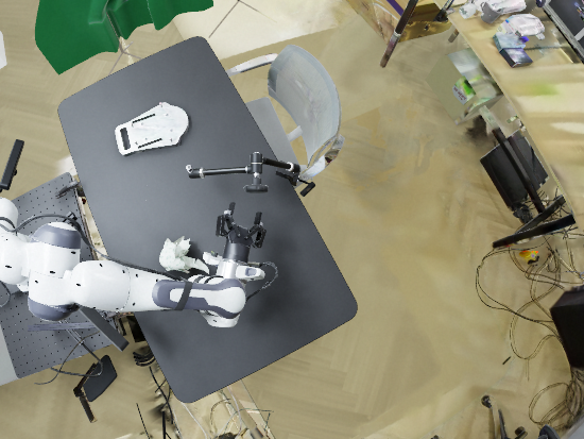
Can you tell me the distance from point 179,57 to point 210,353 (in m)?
1.151

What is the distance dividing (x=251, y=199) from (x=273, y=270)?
0.258 m

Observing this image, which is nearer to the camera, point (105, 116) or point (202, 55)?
point (105, 116)

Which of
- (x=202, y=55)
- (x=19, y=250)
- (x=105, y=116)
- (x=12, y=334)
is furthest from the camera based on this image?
(x=202, y=55)

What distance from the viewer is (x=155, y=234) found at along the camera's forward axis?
4.205 feet

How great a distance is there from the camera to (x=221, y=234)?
3.434 feet

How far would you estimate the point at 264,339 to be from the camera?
1.232 metres

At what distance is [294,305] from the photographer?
1.268 meters

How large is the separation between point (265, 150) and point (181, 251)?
481 mm

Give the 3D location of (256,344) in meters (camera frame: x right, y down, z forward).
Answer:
(-0.115, 0.410, 1.225)

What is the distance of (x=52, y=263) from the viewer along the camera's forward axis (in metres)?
0.687

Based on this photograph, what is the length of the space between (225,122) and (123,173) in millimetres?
422

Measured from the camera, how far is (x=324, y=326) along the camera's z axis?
1260 millimetres

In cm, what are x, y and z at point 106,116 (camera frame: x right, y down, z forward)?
(-72.2, -41.1, 137.3)

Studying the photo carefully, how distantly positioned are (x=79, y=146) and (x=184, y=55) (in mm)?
560

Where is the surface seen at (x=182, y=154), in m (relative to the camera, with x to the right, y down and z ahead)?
(-0.397, -0.237, 1.360)

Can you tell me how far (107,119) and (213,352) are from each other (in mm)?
964

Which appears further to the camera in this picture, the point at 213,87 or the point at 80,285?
the point at 213,87

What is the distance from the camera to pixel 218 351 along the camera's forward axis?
1.208m

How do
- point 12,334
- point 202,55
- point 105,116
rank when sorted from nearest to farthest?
point 12,334
point 105,116
point 202,55

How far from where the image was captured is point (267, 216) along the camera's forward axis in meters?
1.333

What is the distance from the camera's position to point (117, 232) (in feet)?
4.167

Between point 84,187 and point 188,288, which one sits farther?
point 84,187
